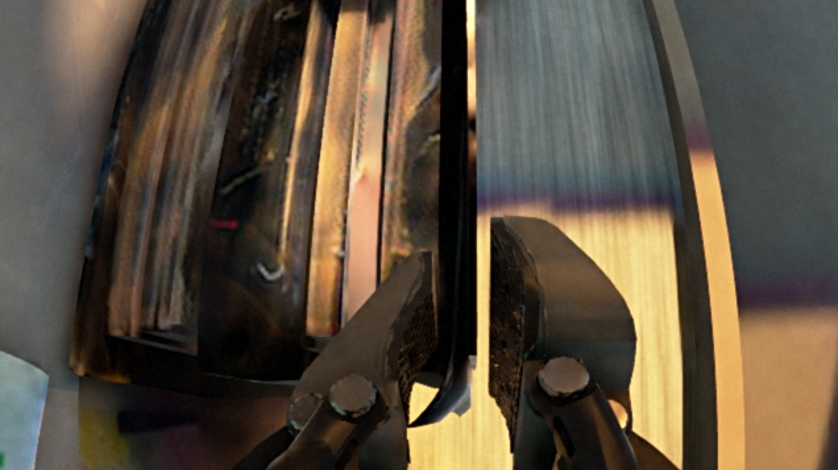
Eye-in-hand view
Counting only the direction the gripper points, point (121, 190) is ahead of the jaw tips by 6 centimetres.
With respect to the gripper tips, the lateral displacement of point (385, 216) is 3 centimetres left.
The approach depth from the fingertips to point (385, 216) is about 5 centimetres.
Measured against the claw, point (121, 190) lies left.
